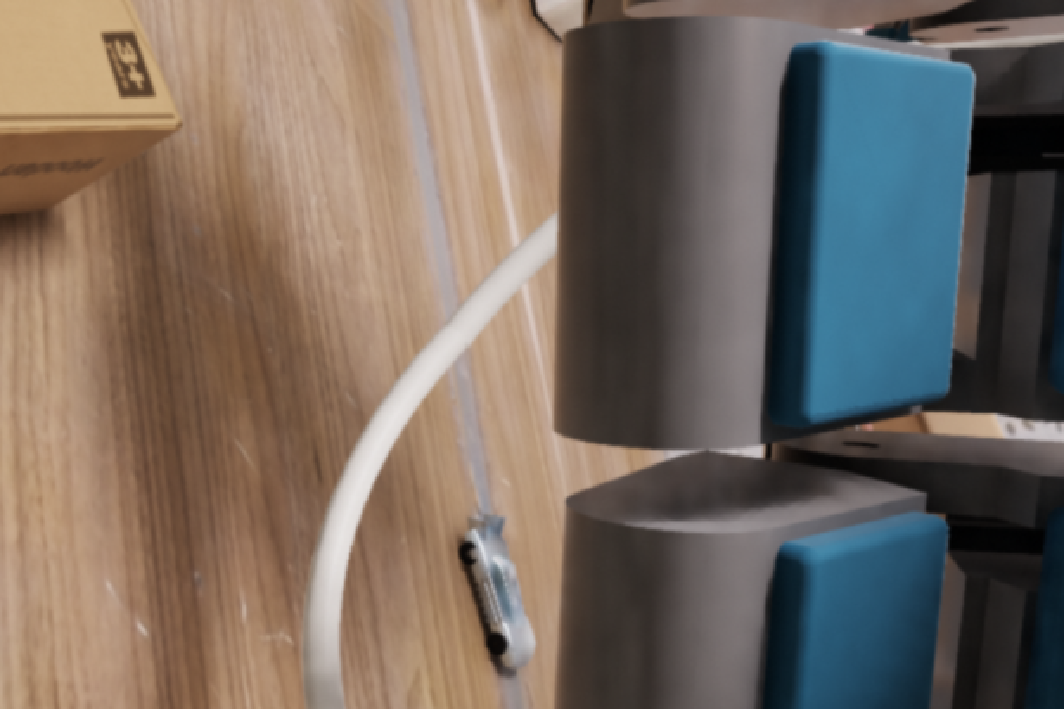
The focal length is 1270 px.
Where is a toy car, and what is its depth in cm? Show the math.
Location: (512, 645)
Endpoints: (478, 518), (513, 669)
Size in pixels = √((513 - 478)² + (669 - 518)²) = 155 px
Actual size ≈ 7.2 cm
Distance = focal length · actual size / size in pixels = 1270 · 7.2 / 155 = 59.0 cm
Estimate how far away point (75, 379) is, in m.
0.429
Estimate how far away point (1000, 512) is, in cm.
9.6
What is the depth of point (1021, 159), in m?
0.100
